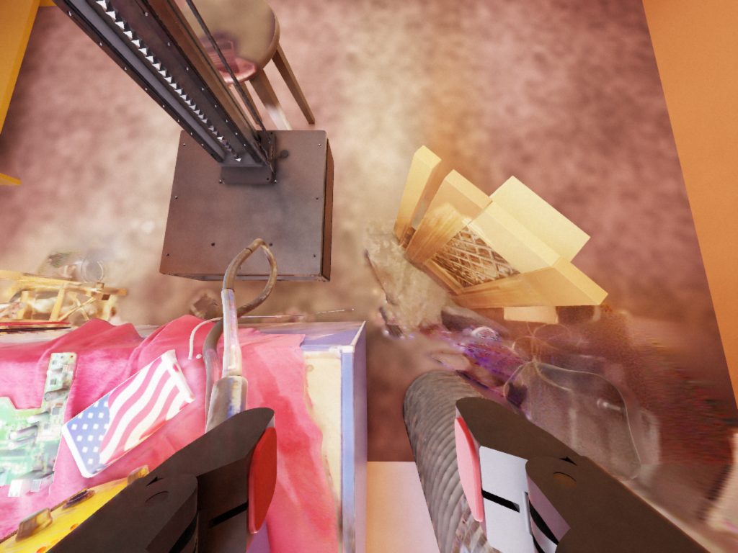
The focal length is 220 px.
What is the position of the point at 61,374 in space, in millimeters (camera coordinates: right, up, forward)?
(-402, -128, 290)

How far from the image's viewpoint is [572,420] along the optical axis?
2.871ft

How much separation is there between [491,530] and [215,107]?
0.763 m

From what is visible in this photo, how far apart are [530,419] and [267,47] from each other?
1.643m

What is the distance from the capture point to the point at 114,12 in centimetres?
35.4

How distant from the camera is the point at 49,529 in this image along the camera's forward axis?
20.2 centimetres

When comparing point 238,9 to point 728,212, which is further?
point 728,212

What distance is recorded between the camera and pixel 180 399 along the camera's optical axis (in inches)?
10.48

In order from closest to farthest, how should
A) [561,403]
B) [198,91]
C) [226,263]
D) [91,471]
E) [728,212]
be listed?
1. [91,471]
2. [198,91]
3. [226,263]
4. [561,403]
5. [728,212]

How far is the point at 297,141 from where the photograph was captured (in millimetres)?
776

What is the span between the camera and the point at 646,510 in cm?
6.1

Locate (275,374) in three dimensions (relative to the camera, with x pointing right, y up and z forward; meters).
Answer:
(-0.122, -0.128, 0.290)

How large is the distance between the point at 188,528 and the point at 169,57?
2.368ft

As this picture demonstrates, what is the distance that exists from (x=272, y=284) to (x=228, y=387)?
0.868 feet

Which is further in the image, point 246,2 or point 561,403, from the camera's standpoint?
point 561,403

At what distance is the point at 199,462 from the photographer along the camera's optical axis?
0.299 ft

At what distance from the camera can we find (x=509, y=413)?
0.116 m
